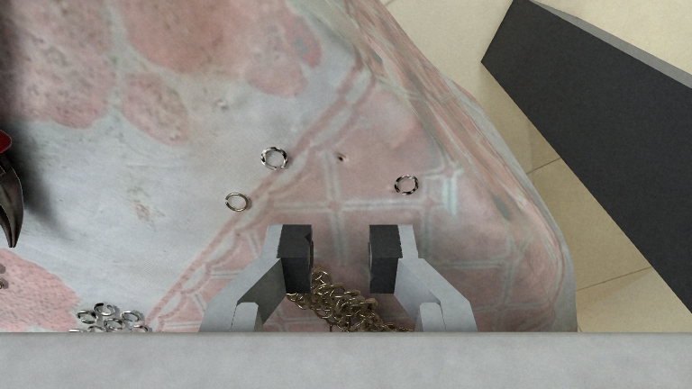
Where does the jump ring chain sit laterally compared with the fingertips?
Answer:
0.9 centimeters right
How long is a straight line from the fingertips to pixel (373, 301)?
Answer:
5.5 centimeters
Pixel (670, 246), left of the hand or right of it?
Answer:
Right
To grab pixel (644, 137), do I steer left or right?
Answer:
Right
How far must the end effector move forward until its tips are level with the jump ring chain?
Answer:
0.7 centimeters
